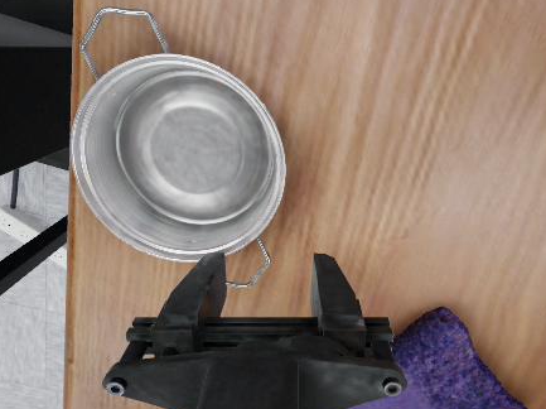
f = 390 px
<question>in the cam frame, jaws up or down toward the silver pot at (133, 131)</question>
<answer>up</answer>
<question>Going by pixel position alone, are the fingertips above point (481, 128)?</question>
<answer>no</answer>
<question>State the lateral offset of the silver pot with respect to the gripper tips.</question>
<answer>left by 7.3 cm</answer>
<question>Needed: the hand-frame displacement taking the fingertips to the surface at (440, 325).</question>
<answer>right by 9.9 cm, down by 5.3 cm and forward by 2.5 cm</answer>
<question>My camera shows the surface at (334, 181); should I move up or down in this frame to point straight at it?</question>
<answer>up</answer>
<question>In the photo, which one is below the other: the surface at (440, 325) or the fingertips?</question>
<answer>the surface at (440, 325)</answer>
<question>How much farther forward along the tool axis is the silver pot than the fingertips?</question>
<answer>4.0 cm</answer>
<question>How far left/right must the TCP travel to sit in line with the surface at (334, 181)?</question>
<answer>right by 3.4 cm</answer>
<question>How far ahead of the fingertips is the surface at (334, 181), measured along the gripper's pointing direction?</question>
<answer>3.9 cm</answer>
